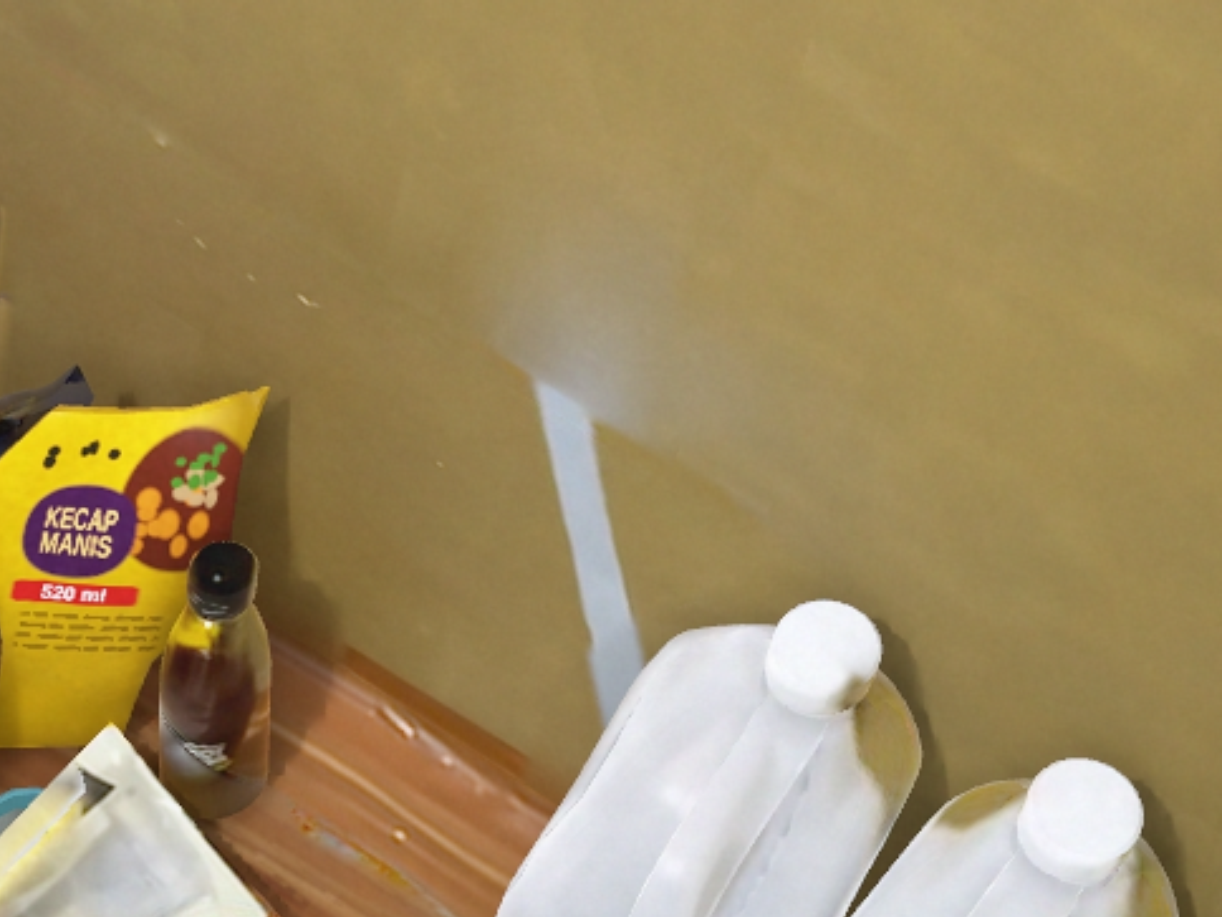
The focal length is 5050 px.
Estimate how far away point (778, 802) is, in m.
2.127
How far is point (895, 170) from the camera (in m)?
1.968
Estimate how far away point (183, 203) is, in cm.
227.5
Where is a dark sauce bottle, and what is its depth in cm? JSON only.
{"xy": [203, 764], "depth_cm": 239.1}
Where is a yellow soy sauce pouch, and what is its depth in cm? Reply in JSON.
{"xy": [87, 493], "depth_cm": 231.3}
